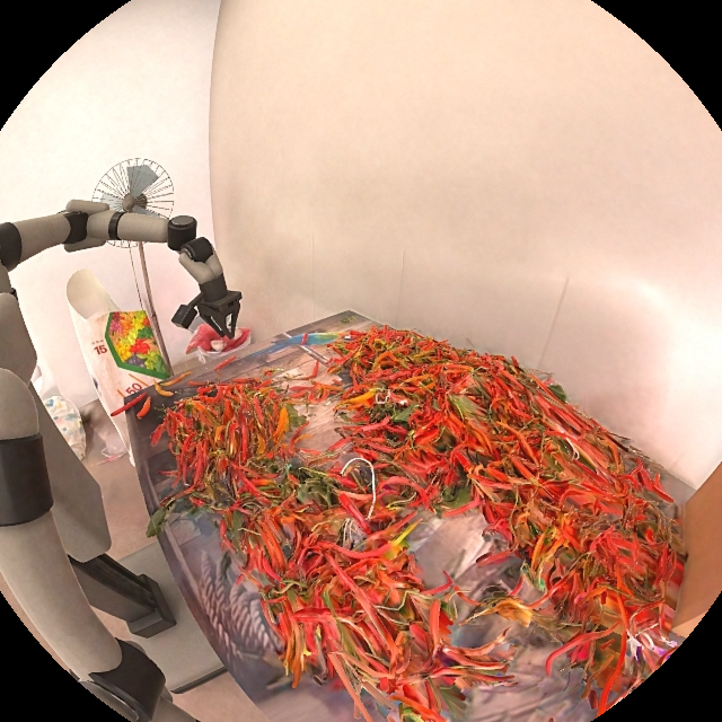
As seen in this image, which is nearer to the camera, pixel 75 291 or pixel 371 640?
pixel 371 640

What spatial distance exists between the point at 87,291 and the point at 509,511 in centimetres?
163.4

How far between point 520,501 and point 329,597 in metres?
0.270

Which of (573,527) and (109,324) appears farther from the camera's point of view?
(109,324)

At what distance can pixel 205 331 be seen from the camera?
1.626 m

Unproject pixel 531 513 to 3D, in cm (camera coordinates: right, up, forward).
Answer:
(22.4, -20.0, 30.5)

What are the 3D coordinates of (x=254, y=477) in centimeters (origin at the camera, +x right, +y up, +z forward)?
(-15.4, -16.8, 38.3)

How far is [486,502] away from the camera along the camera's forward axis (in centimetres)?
34.1

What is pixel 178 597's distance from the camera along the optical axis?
53.7 cm

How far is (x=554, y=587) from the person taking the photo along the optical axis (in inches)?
8.83

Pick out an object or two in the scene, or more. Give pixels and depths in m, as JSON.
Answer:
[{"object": "standing fan", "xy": [135, 184], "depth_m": 0.869}]

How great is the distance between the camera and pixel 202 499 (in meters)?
0.343

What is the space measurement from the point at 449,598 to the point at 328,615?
0.132m

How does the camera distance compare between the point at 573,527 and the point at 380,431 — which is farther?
the point at 380,431

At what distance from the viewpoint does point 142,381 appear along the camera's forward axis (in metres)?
0.985

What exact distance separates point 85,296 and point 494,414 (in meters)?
1.573

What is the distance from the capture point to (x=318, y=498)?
14.29 inches

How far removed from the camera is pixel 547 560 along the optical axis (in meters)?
0.257
